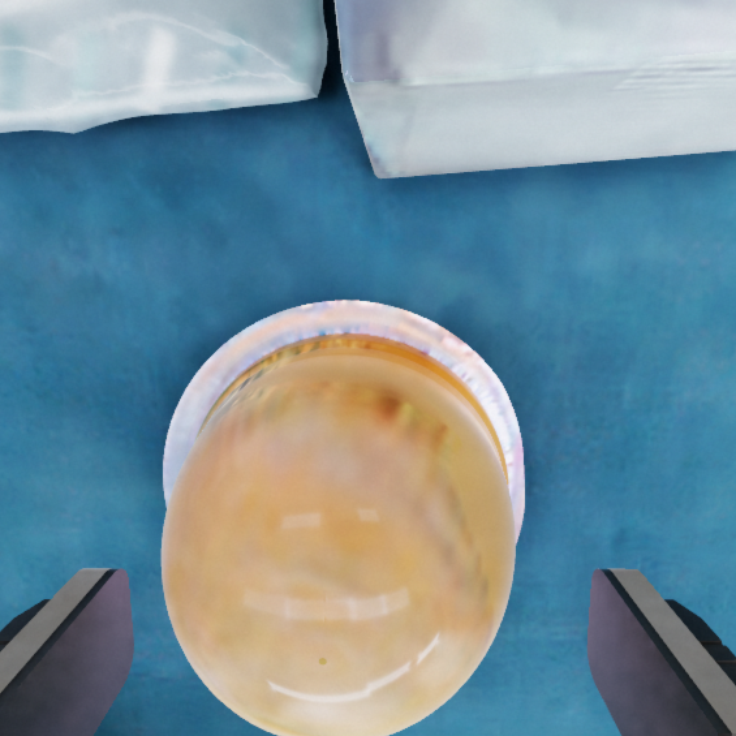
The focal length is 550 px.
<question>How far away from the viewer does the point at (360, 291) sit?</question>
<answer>approx. 12.8cm</answer>
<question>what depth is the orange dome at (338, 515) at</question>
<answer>approx. 8.1cm</answer>
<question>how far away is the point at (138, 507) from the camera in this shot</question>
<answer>approx. 14.1cm</answer>
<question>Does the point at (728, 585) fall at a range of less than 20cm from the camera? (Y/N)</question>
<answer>Y</answer>
